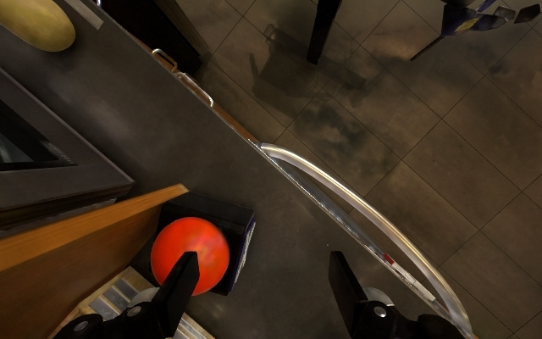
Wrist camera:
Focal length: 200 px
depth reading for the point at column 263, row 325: 32 centimeters
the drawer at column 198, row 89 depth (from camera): 39 centimeters
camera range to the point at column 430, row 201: 111 centimeters
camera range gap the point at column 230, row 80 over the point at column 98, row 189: 89 centimeters
